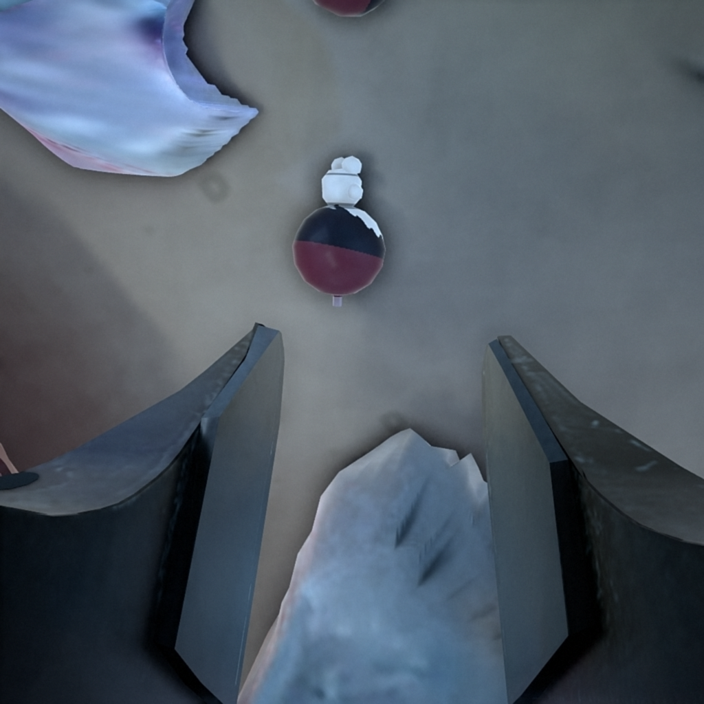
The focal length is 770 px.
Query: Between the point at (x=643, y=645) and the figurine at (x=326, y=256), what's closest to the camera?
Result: the point at (x=643, y=645)
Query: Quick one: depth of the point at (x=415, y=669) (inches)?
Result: about 6.7 in
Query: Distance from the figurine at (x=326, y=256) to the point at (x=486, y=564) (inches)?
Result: about 3.1 in
